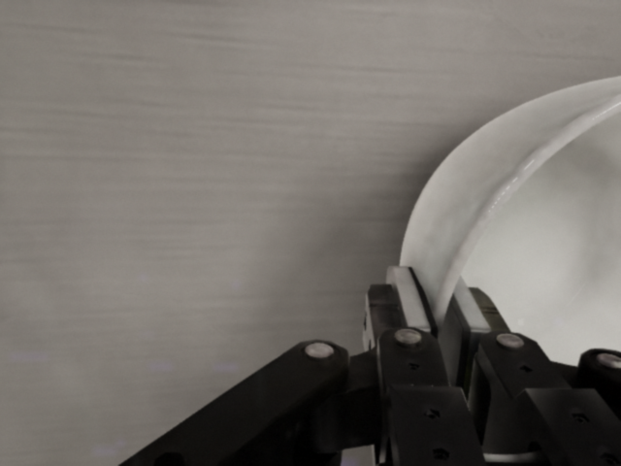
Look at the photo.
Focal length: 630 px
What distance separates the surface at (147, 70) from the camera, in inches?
7.2in
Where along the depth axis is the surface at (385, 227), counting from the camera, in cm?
21.9cm
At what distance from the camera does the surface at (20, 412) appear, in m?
0.212m
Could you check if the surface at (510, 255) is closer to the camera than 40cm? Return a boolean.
true
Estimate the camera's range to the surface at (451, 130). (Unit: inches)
8.3in
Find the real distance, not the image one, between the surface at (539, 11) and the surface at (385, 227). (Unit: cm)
8.7cm
